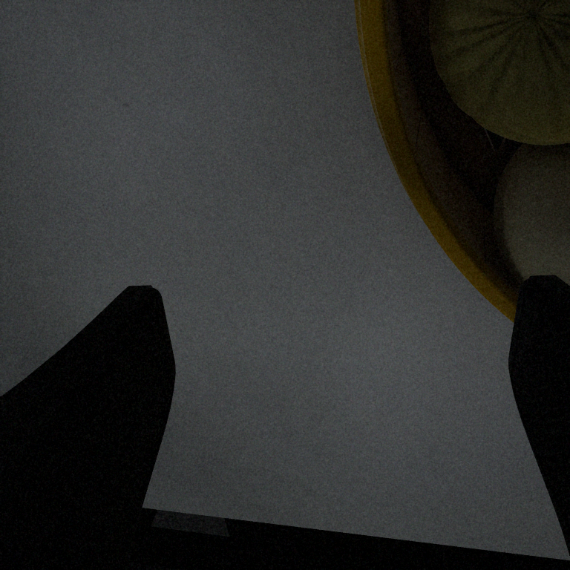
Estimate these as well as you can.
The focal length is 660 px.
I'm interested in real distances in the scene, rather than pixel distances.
Distance from the point at (313, 260) to the point at (553, 13)? A rough figure will do.
around 5 in

Distance between the point at (532, 477) and the point at (463, 107) please
A rough figure will do.
around 8 in

Please tell me the depth of the point at (313, 260) as seen from the camera. A rough figure will do.
around 10 in

Compare the depth of the point at (532, 477) and the point at (173, 205). Which is farther?
the point at (532, 477)

How far back is the point at (258, 476) relative to the point at (360, 93), as seen by the camera? A rough figure will do.
around 5 in

hey which is further back, the point at (463, 107) or the point at (553, 13)
the point at (463, 107)

